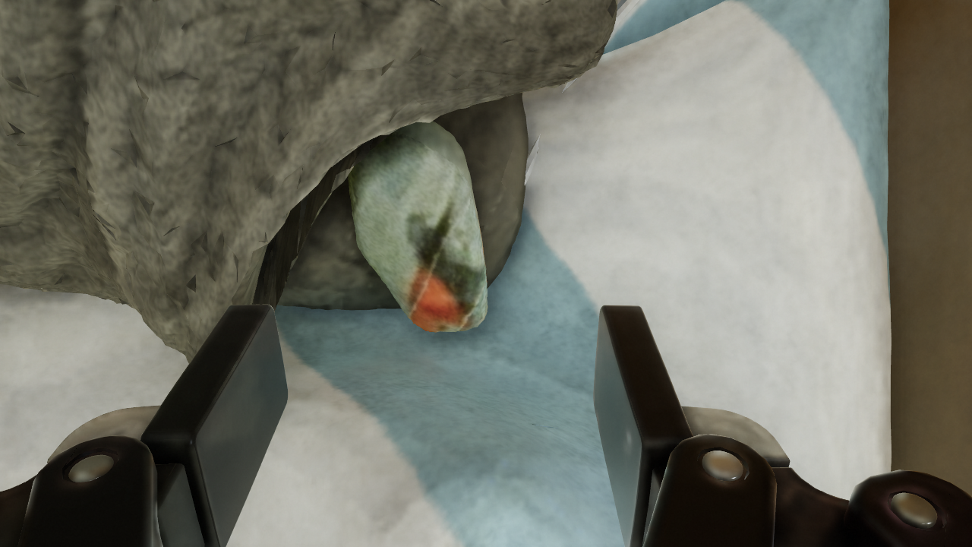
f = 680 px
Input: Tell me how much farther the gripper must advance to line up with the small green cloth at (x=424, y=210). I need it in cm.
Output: Roughly 6.1 cm.
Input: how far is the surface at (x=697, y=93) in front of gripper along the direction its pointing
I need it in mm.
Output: 82 mm from the fingertips.
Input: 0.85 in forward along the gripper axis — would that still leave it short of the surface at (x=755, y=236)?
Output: Yes.
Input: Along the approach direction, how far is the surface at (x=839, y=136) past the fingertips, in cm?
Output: 5.6 cm from the fingertips.
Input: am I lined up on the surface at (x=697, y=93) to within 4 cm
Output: No.
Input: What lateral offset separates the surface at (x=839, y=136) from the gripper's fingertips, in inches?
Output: For the surface at (x=839, y=136): 3.8 in to the right.
